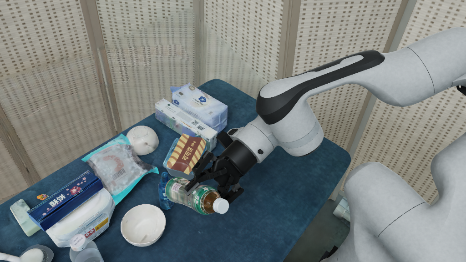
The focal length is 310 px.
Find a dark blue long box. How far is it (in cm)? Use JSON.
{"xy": [51, 209], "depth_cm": 72.6}
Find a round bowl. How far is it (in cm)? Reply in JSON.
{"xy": [145, 227], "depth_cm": 87.9}
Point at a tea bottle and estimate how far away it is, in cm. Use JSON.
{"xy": [204, 204], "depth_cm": 64.8}
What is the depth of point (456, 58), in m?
0.55
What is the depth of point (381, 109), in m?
1.48
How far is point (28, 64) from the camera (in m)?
1.33
